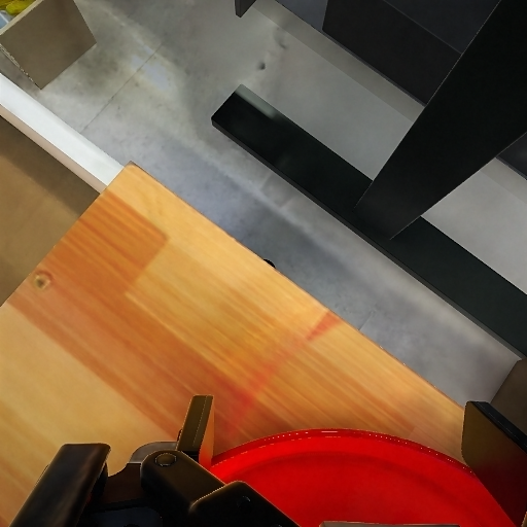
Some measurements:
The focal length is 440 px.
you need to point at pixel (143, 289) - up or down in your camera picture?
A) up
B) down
A

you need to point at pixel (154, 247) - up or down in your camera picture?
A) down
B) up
B

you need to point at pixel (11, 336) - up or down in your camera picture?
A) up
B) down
A

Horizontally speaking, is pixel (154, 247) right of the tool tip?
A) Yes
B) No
B

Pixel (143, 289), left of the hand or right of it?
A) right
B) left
B

